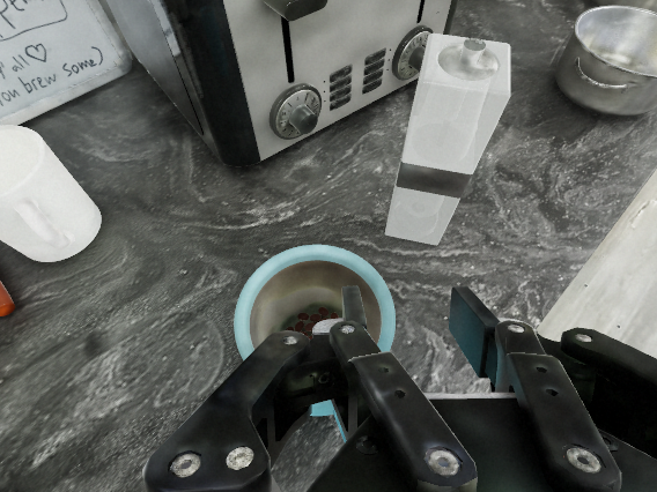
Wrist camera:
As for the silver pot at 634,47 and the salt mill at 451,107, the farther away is the silver pot.
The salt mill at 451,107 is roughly 46mm across.
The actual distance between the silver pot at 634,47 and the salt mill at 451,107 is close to 384mm.
